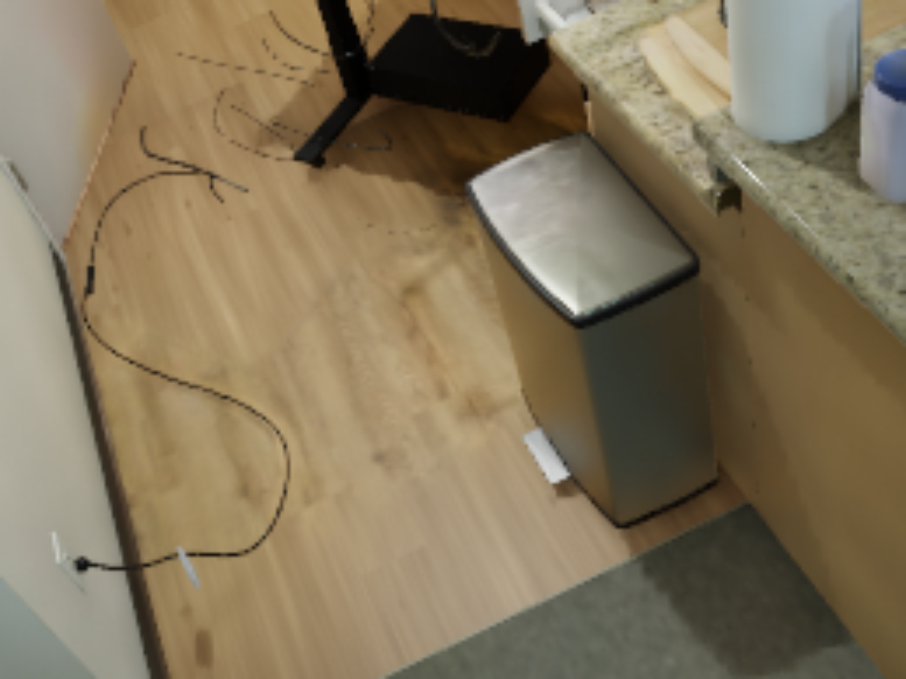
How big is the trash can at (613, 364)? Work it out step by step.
Physical span ~ 77.3 cm
Edge pixels: (562, 137), (649, 520)
Span in the image = sqrt((649 - 562)**2 + (520 - 137)**2) = 393 px
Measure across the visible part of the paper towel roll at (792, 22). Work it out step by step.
Physical span ~ 17.1 cm
Edge pixels: (728, 22), (860, 22)
Span in the image = 860 - 728 = 132 px
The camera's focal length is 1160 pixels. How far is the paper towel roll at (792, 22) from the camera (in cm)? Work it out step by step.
Distance = focal length * physical span / span in the image = 1160 * 17.1 / 132 = 150.3 cm
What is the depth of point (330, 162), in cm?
332.9
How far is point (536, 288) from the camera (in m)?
1.92
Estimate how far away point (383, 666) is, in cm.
221.8
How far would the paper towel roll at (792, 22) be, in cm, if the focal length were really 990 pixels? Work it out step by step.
Distance = focal length * physical span / span in the image = 990 * 17.1 / 132 = 128.2 cm
